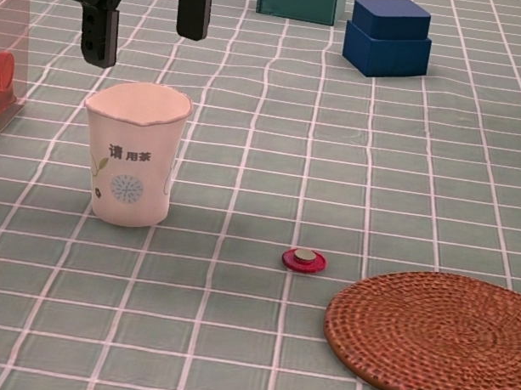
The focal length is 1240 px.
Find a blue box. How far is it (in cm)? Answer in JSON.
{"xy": [400, 48], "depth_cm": 116.3}
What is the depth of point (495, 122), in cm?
108.5
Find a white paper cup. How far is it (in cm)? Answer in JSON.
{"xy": [153, 116], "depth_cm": 86.6}
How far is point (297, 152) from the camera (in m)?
0.981
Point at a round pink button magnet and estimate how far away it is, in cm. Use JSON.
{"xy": [313, 262], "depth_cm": 80.3}
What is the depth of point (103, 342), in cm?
70.1
